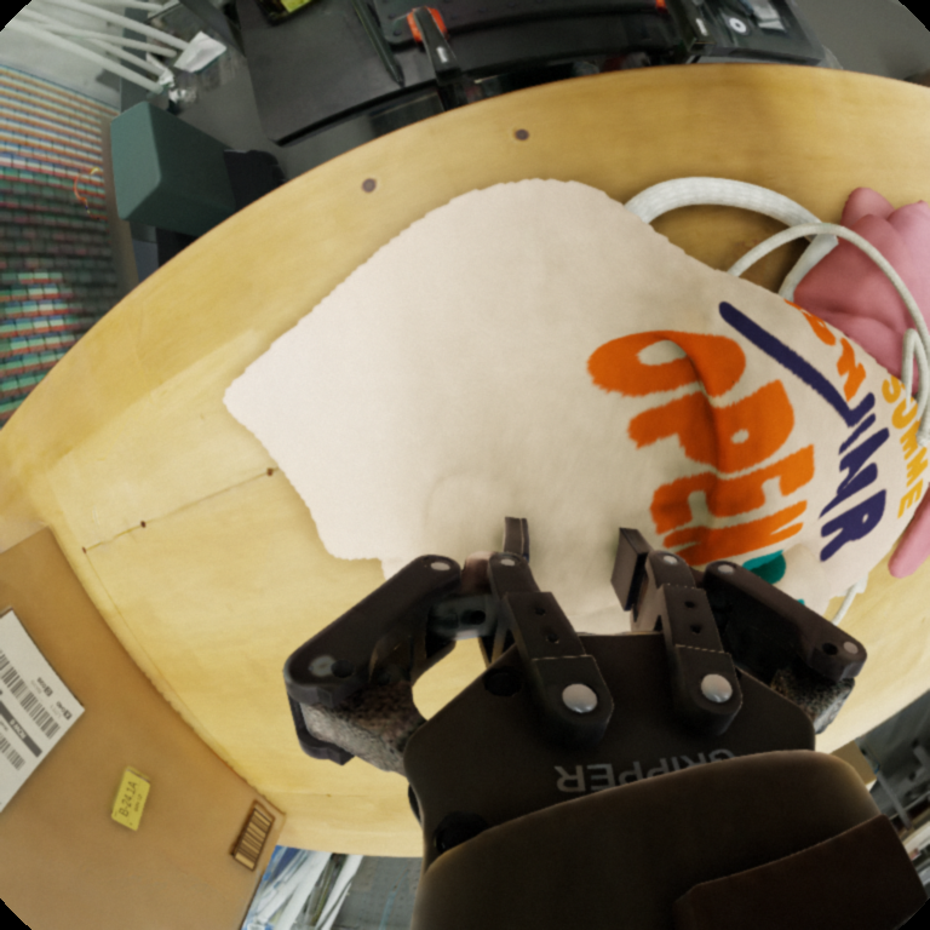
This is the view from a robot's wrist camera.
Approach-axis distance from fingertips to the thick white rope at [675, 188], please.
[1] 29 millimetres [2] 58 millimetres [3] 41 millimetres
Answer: 3
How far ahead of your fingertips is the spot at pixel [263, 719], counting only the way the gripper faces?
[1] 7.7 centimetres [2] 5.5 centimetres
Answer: 2
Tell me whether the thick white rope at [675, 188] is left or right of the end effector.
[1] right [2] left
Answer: 1
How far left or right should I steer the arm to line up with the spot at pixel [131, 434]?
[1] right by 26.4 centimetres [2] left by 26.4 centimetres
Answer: 2
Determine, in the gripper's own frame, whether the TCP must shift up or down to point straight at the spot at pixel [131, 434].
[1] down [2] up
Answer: 2
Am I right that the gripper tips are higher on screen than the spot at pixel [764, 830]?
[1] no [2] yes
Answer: 2
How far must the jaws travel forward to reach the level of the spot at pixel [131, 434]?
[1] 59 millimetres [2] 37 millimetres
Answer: 1
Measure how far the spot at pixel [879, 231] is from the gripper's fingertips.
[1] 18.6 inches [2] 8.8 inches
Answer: 2
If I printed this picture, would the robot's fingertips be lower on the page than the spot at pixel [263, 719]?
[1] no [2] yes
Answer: 1
